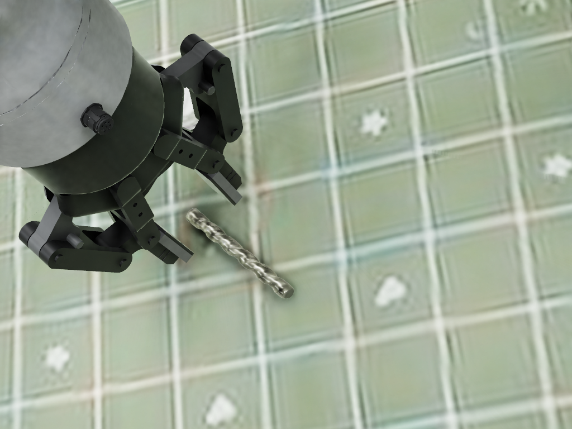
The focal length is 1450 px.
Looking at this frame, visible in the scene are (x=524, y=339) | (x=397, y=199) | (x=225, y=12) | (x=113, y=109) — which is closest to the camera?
(x=113, y=109)

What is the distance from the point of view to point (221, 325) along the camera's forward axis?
77.2 centimetres

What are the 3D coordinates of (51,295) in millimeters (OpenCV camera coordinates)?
(-132, 46, 817)

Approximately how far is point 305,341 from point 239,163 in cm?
11.5

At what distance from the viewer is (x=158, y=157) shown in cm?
70.7

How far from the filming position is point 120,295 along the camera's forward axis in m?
0.801

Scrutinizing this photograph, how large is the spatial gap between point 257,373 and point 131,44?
0.210 meters

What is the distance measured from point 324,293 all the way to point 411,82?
0.126 m

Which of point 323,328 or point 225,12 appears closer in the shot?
point 323,328

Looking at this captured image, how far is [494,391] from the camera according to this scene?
2.312 ft

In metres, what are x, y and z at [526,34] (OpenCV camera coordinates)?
(0.128, -0.096, 0.773)

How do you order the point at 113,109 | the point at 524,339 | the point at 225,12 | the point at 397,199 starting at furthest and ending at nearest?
1. the point at 225,12
2. the point at 397,199
3. the point at 524,339
4. the point at 113,109

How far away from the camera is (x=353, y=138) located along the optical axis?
0.787 metres

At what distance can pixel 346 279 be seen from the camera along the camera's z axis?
75.6 centimetres

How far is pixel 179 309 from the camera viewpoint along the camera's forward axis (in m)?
0.784

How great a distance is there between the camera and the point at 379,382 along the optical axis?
2.387 feet

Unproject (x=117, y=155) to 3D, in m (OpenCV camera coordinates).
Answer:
(-0.074, -0.026, 0.640)

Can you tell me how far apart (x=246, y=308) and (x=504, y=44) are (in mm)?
198

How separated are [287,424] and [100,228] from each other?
0.138 metres

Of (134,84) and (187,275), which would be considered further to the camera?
(187,275)

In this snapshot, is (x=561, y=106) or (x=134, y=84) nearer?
(x=134, y=84)

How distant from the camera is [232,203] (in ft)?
2.543

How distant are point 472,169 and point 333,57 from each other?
0.112 metres
